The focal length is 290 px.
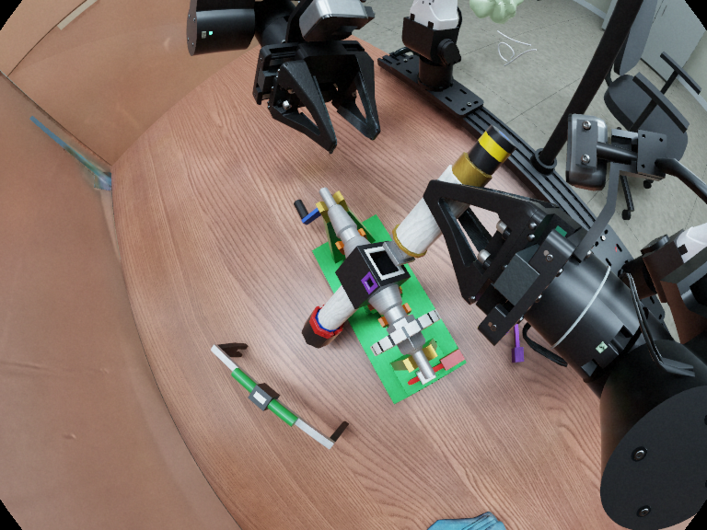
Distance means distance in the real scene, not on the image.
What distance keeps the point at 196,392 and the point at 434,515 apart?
43.6cm

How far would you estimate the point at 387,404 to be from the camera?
376 mm

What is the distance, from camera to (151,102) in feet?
2.029

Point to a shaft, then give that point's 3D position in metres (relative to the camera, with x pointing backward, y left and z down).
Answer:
[376,272], at (-0.235, -0.019, 0.006)

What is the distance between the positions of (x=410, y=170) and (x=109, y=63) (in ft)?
2.682

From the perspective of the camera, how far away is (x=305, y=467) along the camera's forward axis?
36.4 cm

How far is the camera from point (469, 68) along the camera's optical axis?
57.12 inches

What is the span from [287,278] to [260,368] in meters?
0.150

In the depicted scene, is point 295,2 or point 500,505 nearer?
point 500,505

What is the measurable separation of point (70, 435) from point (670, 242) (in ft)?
2.543

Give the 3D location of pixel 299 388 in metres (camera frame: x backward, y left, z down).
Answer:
(-0.402, 0.080, 0.183)

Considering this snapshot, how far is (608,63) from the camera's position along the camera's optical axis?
0.177 meters

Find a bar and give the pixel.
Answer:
[281,410]

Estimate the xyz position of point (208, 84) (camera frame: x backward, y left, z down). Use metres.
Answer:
(-0.671, 0.426, -0.531)

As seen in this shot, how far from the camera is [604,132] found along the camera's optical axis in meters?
0.098

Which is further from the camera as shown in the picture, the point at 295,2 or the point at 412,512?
the point at 295,2

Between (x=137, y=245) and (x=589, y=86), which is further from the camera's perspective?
(x=137, y=245)

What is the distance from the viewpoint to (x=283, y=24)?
208 millimetres

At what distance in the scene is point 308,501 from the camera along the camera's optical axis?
1.135ft
